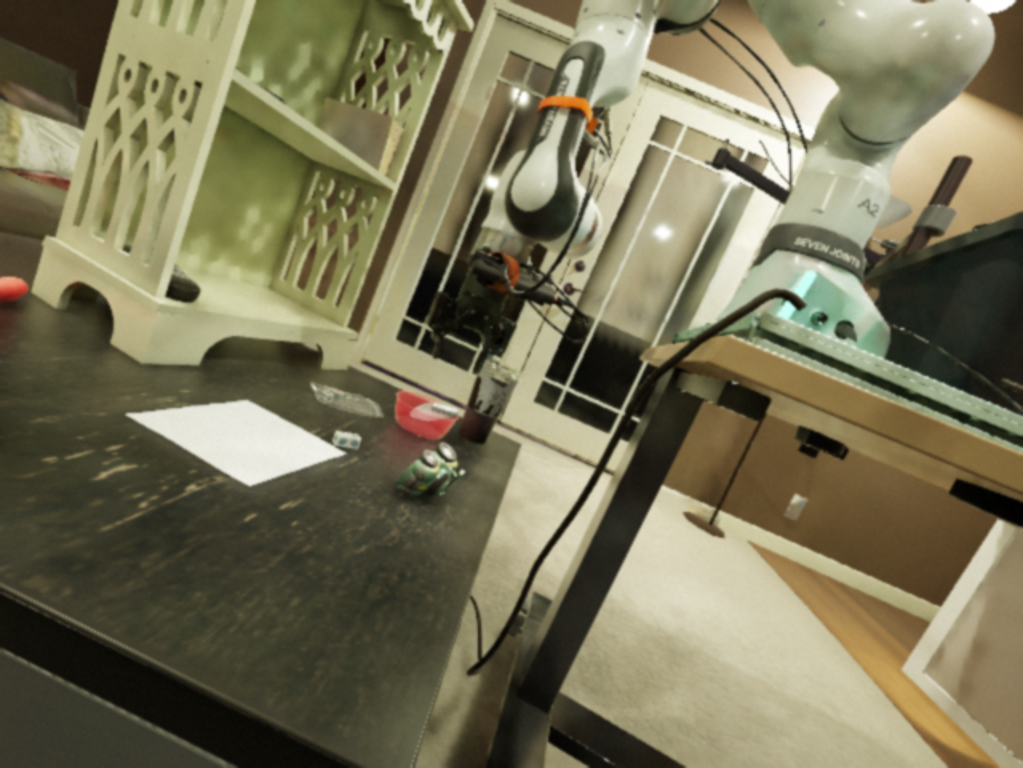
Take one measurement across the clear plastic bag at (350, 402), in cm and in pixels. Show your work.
Real span ≈ 11.3 cm
Opposite edges: (314, 393), (381, 410)
Apparent span = √((381 - 314)² + (410 - 393)²) = 69 px
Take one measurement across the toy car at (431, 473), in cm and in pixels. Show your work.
Real span ≈ 8.2 cm
Opposite edges: (410, 495), (454, 451)
Apparent span = √((454 - 410)² + (495 - 451)²) = 62 px
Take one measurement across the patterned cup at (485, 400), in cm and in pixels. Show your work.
Real span ≈ 14.5 cm
Opposite edges: (466, 439), (500, 373)
Apparent span = √((500 - 466)² + (439 - 373)²) = 74 px
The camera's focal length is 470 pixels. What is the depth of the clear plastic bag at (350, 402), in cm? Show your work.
Depth = focal length × real span / apparent span = 470 × 11.3 / 69 = 77.0 cm
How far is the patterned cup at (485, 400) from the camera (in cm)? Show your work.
Depth = focal length × real span / apparent span = 470 × 14.5 / 74 = 92.1 cm
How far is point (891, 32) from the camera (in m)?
0.516
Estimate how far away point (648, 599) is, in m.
1.468
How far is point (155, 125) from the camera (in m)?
0.628
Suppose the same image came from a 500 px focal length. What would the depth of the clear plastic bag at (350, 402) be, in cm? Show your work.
Depth = focal length × real span / apparent span = 500 × 11.3 / 69 = 81.9 cm
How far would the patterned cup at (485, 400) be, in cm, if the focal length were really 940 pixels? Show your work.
Depth = focal length × real span / apparent span = 940 × 14.5 / 74 = 184.2 cm
